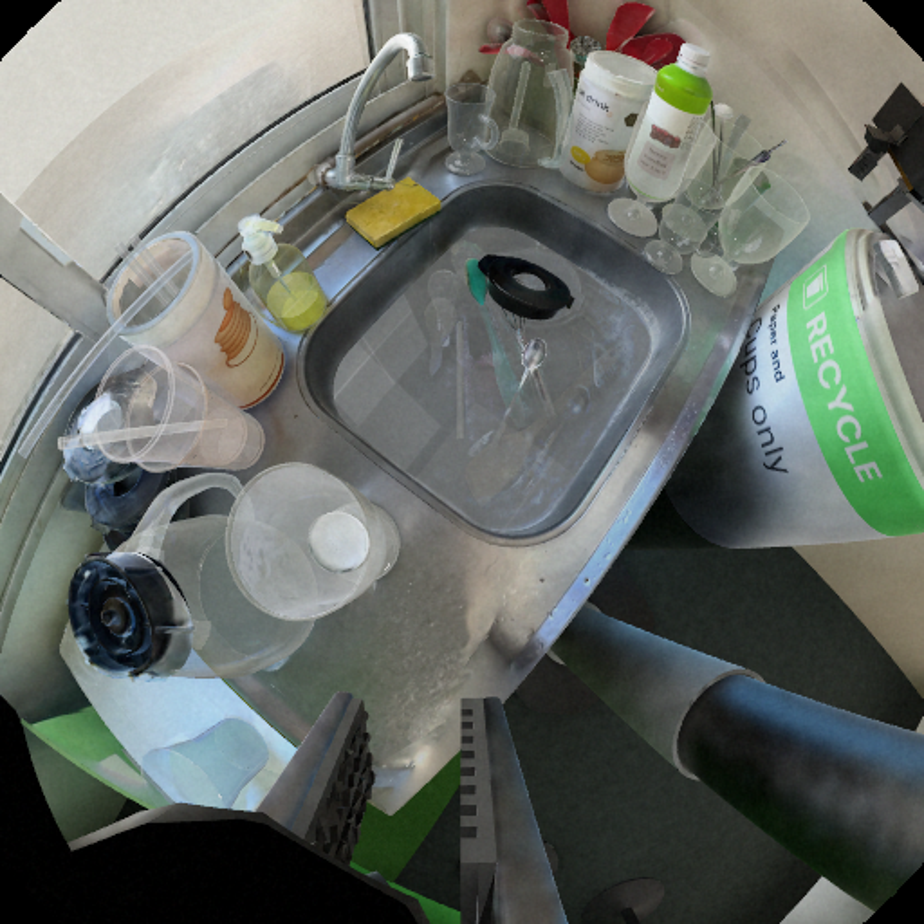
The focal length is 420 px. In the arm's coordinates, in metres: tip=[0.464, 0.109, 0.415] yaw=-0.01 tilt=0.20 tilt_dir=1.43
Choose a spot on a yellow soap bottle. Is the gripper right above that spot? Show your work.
Yellow soap bottle: at (280, 284)
Spot straight below the gripper: (444, 586)
Error right in the image: about -0.161 m
Error up in the image: about 0.280 m
Image right, in the arm's axes = (cos(yaw), sin(yaw)) = (cos(-0.01), sin(-0.01)) = (1.000, -0.010)
Image up, in the arm's axes = (-sin(yaw), cos(yaw)) = (0.010, 1.000)
Move = error right * image right + error up * image up = -0.161 * (1.000, -0.010) + 0.280 * (0.010, 1.000) = (-0.158, 0.282) m
Target = tip + move = (0.464, 0.109) + (-0.158, 0.282) = (0.306, 0.391) m
Length of the move = sqrt((-0.158)^2 + 0.282^2) = 0.323 m
Lined up (within 0.02 m)? 0.323 >= 0.02, so no
